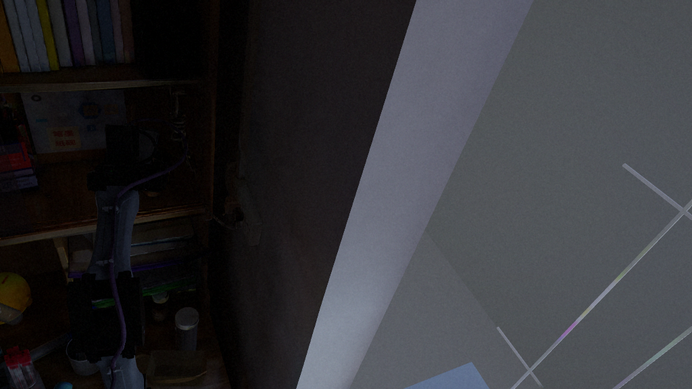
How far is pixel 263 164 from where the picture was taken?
93.2cm

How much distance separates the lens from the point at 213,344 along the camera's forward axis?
1.304 metres

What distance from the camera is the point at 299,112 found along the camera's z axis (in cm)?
72.7

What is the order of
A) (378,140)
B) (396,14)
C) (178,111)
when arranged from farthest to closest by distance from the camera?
(178,111) > (378,140) > (396,14)

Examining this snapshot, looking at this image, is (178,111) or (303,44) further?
(178,111)

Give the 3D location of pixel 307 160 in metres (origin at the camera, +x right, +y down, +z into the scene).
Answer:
(-0.060, -0.054, 0.724)

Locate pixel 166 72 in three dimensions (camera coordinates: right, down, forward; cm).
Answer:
(-35.2, -23.9, 89.7)

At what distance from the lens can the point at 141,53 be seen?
0.900m

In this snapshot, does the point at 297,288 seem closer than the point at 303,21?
No

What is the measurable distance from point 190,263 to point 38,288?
1.448ft

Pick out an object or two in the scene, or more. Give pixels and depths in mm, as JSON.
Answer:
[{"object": "book", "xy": [88, 58], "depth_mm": 871}]

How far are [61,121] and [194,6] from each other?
43.5 centimetres

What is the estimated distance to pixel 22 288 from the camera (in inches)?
46.95

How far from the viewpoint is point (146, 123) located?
3.853 feet

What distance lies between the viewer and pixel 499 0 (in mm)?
488

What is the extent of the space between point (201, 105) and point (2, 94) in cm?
40.6

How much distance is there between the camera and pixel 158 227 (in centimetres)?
125.8

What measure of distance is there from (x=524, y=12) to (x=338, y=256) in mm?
405
